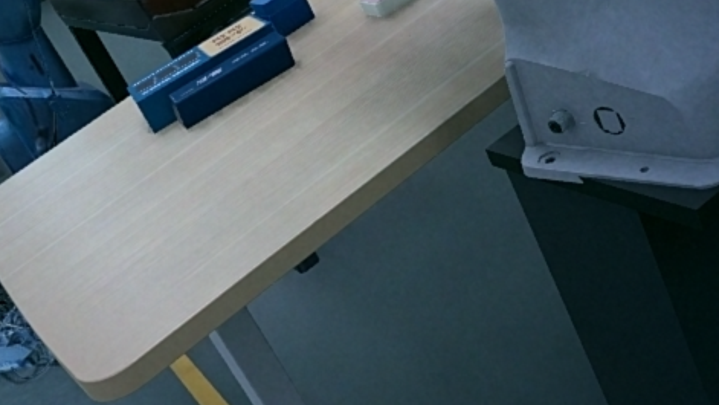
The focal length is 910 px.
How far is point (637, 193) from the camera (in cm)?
58.9
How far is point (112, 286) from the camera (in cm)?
88.7
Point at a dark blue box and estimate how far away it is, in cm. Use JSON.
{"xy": [203, 89], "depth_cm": 115.2}
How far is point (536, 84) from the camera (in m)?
0.648
